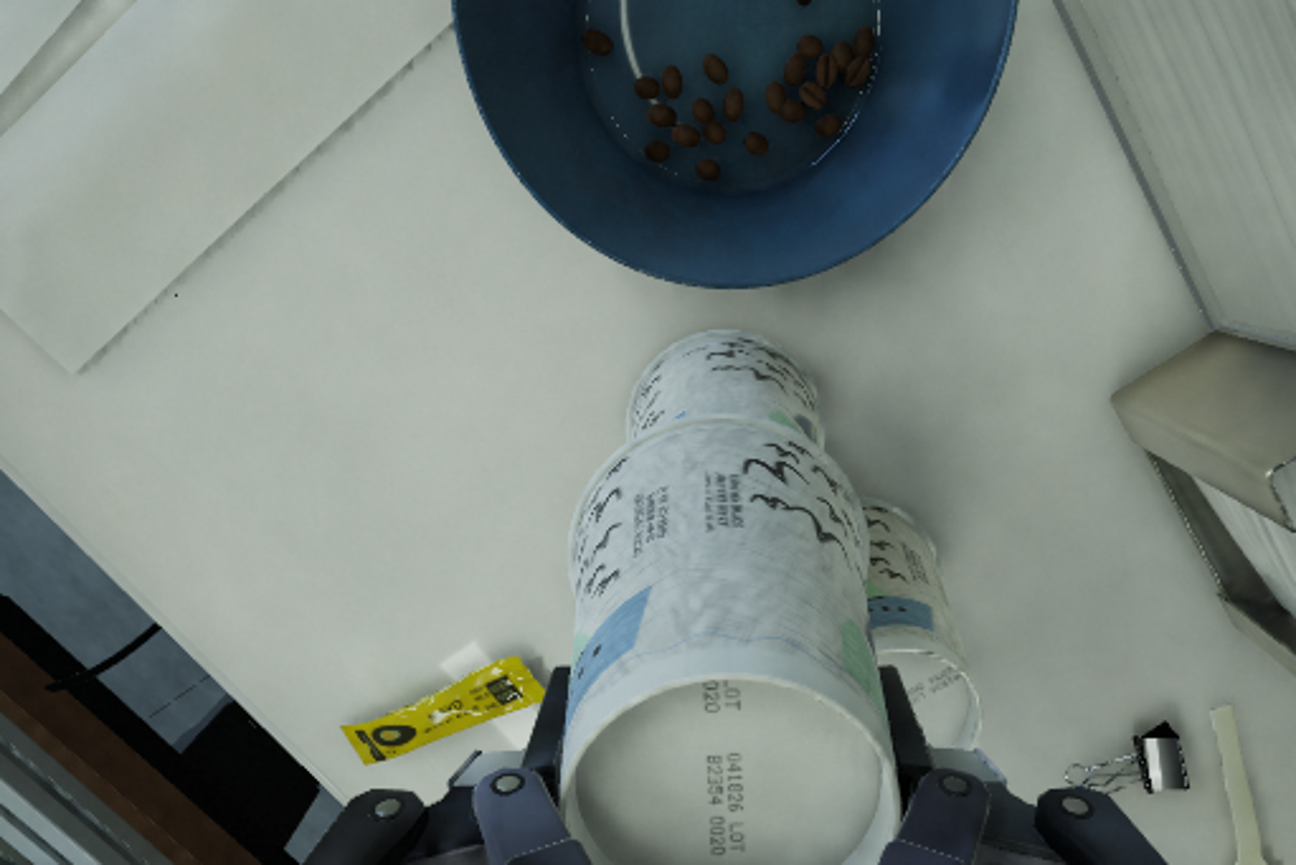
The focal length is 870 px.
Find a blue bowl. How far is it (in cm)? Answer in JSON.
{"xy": [582, 100], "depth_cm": 32.9}
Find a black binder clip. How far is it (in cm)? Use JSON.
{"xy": [1162, 749], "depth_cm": 42.7}
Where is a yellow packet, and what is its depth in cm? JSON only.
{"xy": [480, 698], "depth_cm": 42.4}
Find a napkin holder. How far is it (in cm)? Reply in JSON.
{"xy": [1276, 394], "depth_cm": 30.4}
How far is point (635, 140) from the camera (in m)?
0.340
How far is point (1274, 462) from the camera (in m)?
0.275
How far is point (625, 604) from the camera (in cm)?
17.2
